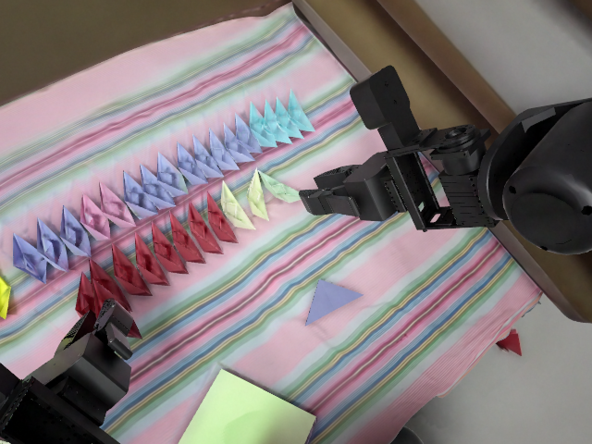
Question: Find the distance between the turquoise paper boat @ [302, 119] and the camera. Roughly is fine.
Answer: 0.65 m.

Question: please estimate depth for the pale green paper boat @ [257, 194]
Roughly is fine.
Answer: 0.59 m.

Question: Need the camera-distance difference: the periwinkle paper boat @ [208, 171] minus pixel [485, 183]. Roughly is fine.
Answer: 0.27 m.

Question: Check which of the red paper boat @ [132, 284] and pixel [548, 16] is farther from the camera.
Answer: The red paper boat @ [132, 284].

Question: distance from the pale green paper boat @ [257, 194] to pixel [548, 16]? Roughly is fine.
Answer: 0.41 m.

